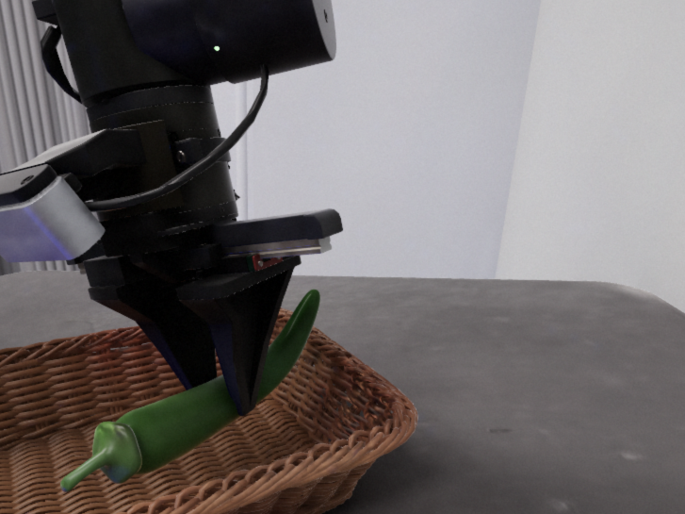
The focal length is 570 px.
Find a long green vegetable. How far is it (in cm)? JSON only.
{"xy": [154, 445], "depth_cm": 24.1}
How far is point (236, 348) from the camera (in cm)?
26.8
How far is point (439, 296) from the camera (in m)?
0.652
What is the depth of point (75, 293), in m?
0.627
